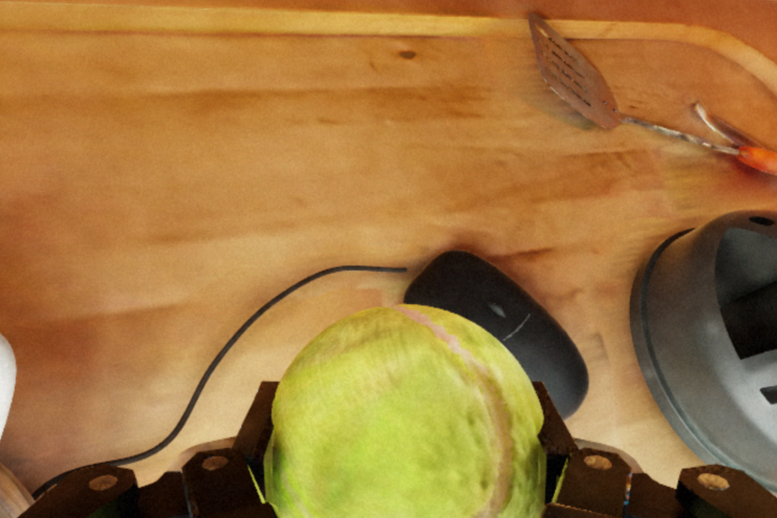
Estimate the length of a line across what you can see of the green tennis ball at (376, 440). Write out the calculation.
Actual size ≈ 5.3 cm
Endpoints: (274, 440), (536, 440)
Size in pixels = 536 − 274 = 262 px
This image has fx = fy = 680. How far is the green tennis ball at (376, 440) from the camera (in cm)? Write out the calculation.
Depth = focal length × actual size / size in pixels = 680 × 5.3 / 262 = 13.8 cm
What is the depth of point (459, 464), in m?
0.127
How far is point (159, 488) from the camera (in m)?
0.127
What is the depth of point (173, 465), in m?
0.135
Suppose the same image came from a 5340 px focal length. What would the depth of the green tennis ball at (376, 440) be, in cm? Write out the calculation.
Depth = focal length × actual size / size in pixels = 5340 × 5.3 / 262 = 108.0 cm
